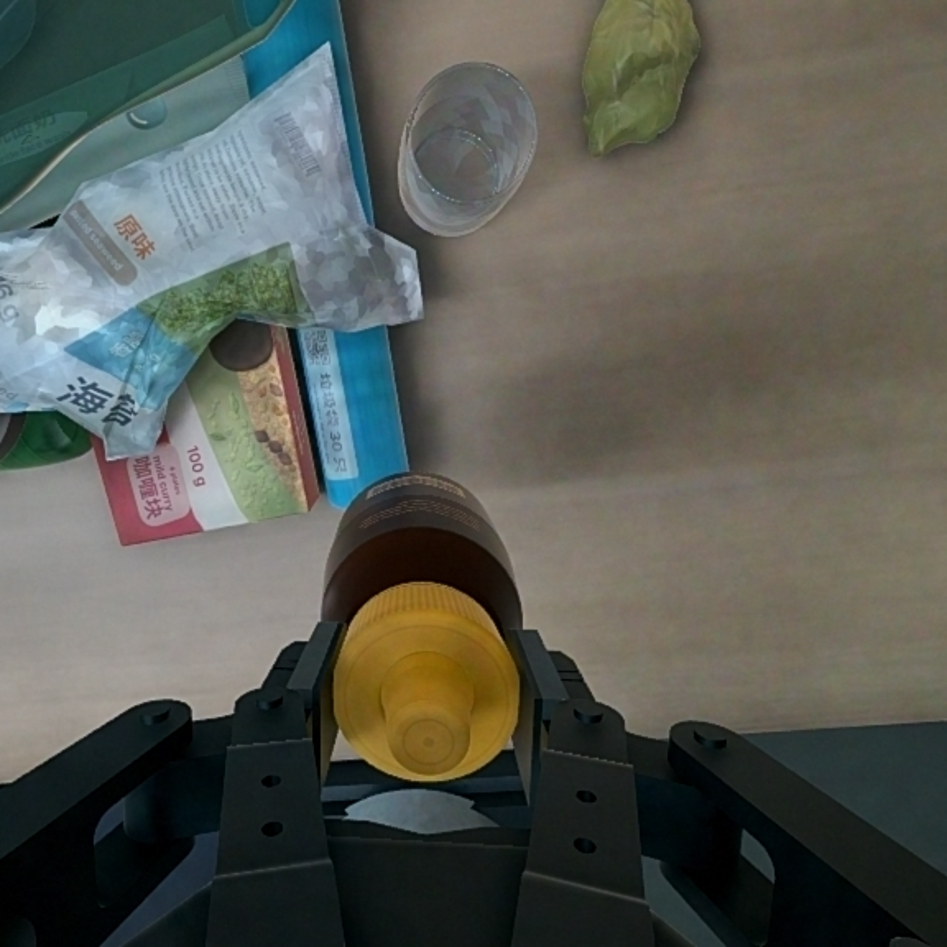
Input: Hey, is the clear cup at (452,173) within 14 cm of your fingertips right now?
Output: nope
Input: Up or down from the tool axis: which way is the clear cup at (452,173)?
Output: up
